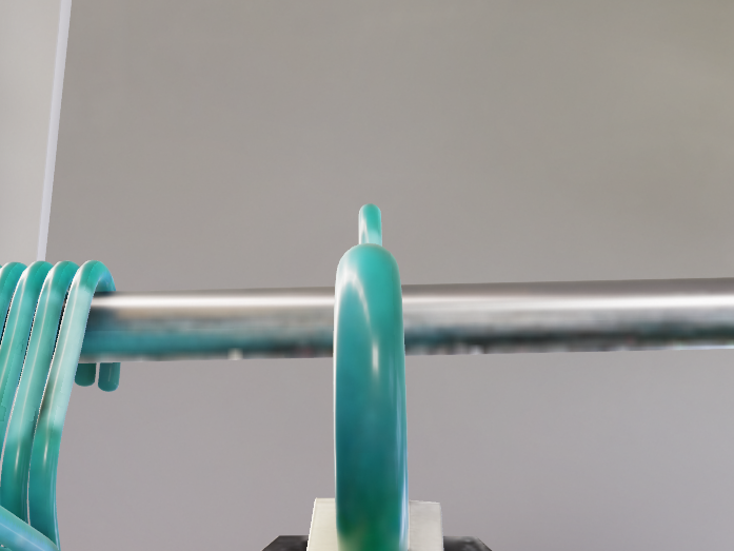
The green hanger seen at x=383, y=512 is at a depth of 5.3 inches.
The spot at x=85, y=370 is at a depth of 16.8 inches.
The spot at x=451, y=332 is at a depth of 15.6 inches.
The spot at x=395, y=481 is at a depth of 5.3 inches.
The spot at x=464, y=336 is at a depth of 15.6 inches.
